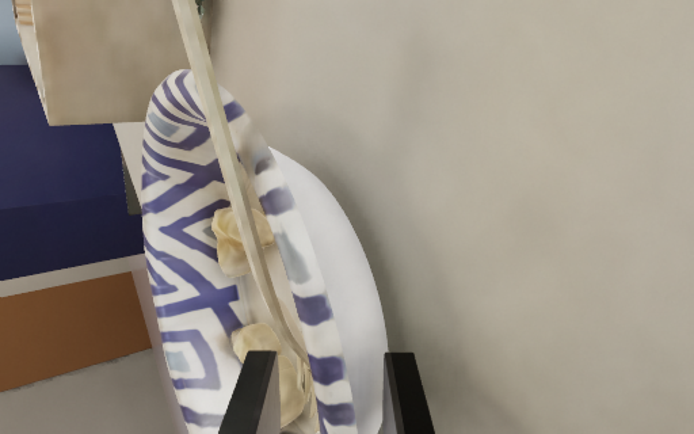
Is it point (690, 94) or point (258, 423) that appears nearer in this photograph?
point (690, 94)

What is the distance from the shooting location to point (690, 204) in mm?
63

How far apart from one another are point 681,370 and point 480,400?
0.043 meters

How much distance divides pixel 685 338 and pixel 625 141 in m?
0.029

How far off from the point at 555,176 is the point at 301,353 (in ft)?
0.261

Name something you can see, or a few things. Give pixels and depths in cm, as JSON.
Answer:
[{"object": "beige fork", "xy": [197, 53], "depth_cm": 7.4}]

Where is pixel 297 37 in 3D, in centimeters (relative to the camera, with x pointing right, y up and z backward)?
(-1.5, 5.3, -13.9)

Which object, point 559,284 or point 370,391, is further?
point 370,391

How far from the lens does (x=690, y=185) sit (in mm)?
63

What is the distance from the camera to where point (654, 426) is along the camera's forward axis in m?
0.072

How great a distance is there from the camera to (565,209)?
0.078 m

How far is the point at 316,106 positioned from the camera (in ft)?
0.448

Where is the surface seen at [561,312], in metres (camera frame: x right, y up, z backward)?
(0.038, -0.017, -0.082)

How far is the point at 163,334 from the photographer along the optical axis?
0.201m

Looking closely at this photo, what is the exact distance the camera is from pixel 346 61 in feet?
0.398

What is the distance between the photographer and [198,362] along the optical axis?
0.643ft

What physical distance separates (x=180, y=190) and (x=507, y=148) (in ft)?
0.440

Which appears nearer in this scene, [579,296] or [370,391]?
[579,296]
